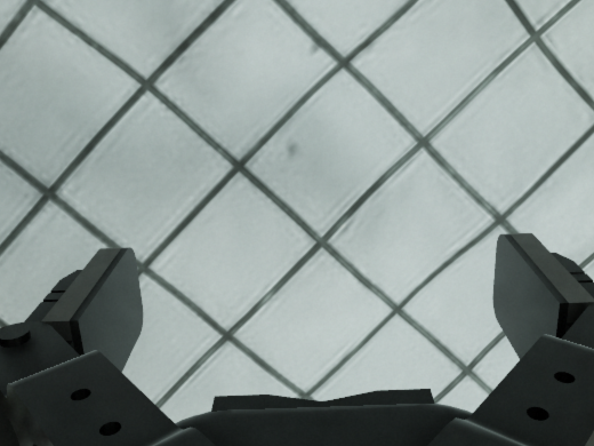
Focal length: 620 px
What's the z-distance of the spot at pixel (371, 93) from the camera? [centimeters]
Roughly 20.0 cm.
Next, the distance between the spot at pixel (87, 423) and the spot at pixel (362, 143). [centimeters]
Roughly 14.8 cm.
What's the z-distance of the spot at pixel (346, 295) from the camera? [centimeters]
Roughly 21.8 cm.
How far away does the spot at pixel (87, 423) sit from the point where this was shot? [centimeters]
Roughly 7.4 cm.
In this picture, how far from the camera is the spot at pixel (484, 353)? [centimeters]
Roughly 23.3 cm.
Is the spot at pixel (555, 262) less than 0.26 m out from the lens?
Yes.
